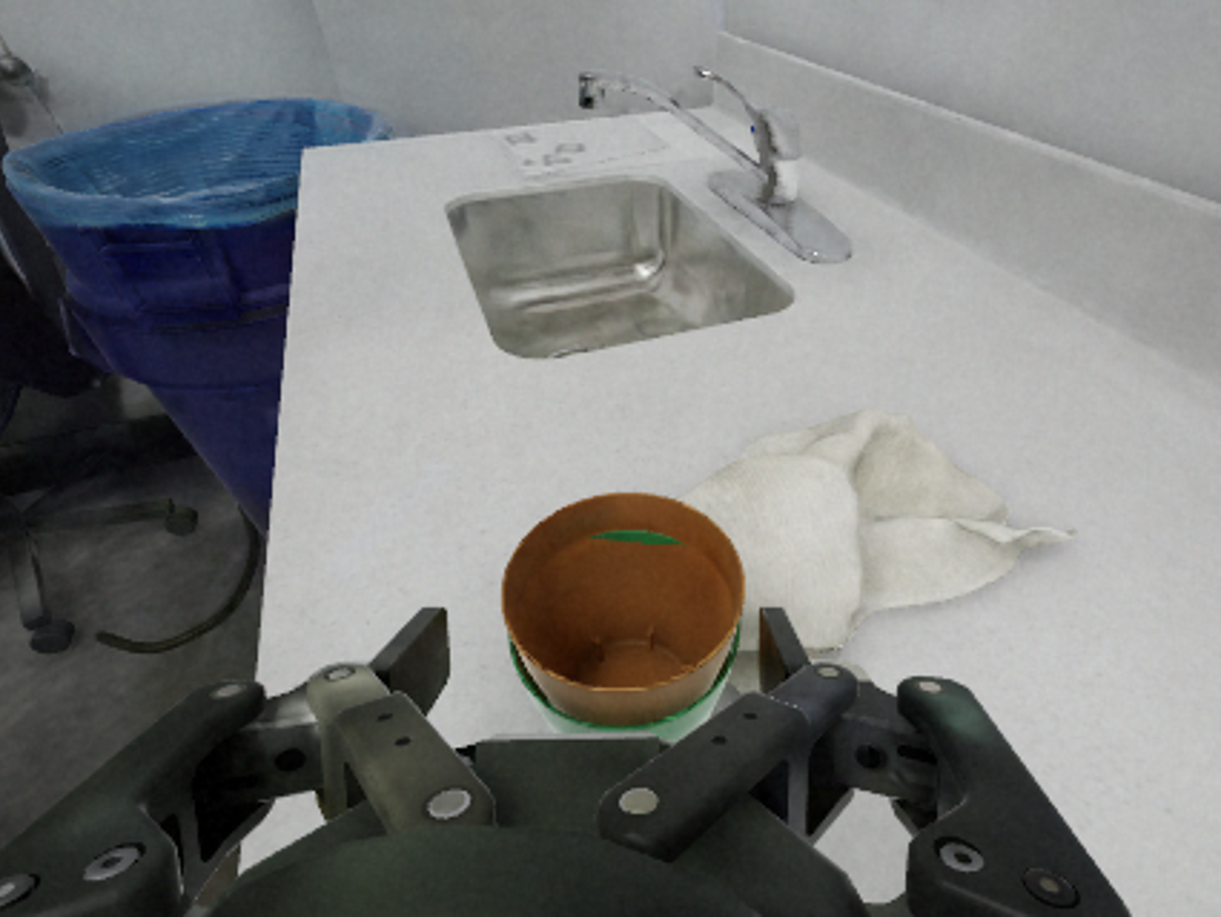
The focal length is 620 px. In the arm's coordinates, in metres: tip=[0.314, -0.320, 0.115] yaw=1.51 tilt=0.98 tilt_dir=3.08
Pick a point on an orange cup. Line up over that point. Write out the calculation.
Orange cup: at (589, 663)
Going straight down, the gripper lands at: (619, 736)
Gap right in the picture ≈ -0.014 m
Gap up in the picture ≈ 0.030 m
Picture right, in the arm's axes = (cos(yaw), sin(yaw)) = (cos(1.51), sin(1.51)) = (0.061, 0.998)
Picture up, in the arm's axes = (-sin(yaw), cos(yaw)) = (-0.998, 0.061)
Move = gap right · picture right + gap up · picture up = -0.014 · (0.061, 0.998) + 0.030 · (-0.998, 0.061) = (-0.031, -0.012) m
Target = tip + move = (0.314, -0.320) + (-0.031, -0.012) = (0.283, -0.332) m
Distance to move = √((-0.031)² + (-0.012)²) = 0.033 m
Lined up to begin with (within 0.02 m)? 0.033 ≥ 0.02, so no
